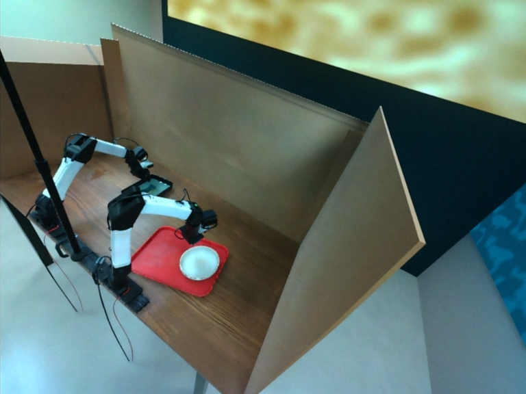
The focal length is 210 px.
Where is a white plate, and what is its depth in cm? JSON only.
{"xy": [205, 265], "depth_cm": 104.4}
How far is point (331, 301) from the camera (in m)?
0.334
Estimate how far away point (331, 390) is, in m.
1.394
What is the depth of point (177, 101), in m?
1.331
